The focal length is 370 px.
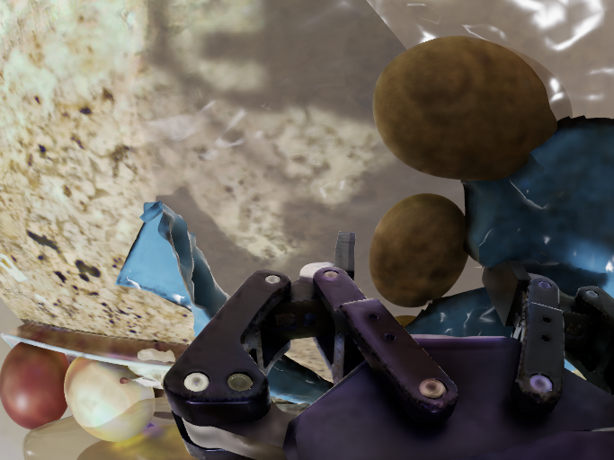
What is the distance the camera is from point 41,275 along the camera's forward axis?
0.842ft

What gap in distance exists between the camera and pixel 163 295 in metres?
0.223

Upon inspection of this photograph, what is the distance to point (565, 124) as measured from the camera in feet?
0.320

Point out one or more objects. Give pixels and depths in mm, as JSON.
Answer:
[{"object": "brown potato", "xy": [429, 266], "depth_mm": 145}]

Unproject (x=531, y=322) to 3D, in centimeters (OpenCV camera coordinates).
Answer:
(6.0, 2.7, 8.4)

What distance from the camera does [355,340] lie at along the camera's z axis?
0.088 metres

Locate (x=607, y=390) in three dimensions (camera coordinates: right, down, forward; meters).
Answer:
(0.095, 0.056, 0.083)

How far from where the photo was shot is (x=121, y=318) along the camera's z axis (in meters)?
0.288

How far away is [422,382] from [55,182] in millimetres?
218

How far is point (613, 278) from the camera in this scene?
0.366 ft

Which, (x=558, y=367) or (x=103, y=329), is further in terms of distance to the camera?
(x=103, y=329)

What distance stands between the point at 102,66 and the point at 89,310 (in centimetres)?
23.2

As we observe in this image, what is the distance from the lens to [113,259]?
230 millimetres

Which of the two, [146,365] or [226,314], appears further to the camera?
[146,365]

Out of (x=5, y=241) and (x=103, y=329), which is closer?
(x=5, y=241)

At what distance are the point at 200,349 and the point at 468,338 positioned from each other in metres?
0.071

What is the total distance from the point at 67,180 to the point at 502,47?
0.224 meters

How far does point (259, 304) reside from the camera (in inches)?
4.02
